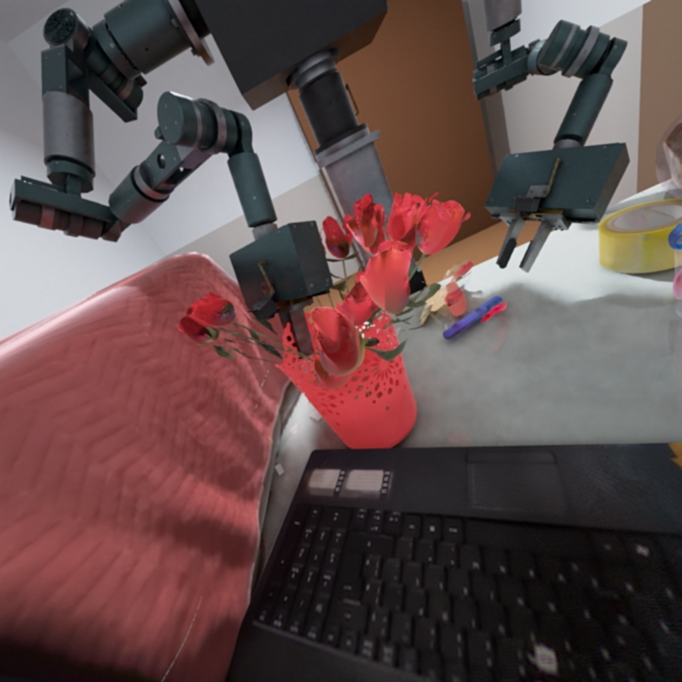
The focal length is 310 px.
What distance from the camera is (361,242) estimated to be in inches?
15.27

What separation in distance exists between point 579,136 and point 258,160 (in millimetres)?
437

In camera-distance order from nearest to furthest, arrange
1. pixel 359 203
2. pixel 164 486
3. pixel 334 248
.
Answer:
1. pixel 164 486
2. pixel 359 203
3. pixel 334 248

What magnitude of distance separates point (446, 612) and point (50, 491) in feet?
0.976

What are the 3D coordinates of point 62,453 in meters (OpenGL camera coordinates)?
(-0.200, -0.081, -0.219)

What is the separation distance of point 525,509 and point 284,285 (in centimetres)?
33.8

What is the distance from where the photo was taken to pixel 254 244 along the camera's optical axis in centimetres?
39.3

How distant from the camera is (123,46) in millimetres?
567

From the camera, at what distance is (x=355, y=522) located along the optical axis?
32.4 centimetres

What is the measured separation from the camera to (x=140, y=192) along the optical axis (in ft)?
1.421

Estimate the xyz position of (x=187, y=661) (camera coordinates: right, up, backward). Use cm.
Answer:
(-11.8, -24.6, -23.4)

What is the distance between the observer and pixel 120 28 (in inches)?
21.81

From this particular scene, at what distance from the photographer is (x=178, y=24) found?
555mm

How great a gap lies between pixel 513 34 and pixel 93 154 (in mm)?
852

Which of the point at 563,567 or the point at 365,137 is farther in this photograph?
the point at 365,137

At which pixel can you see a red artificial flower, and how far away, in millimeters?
(222, 314), 396 millimeters

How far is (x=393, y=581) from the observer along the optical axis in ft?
0.873

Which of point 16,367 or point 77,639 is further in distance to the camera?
point 16,367
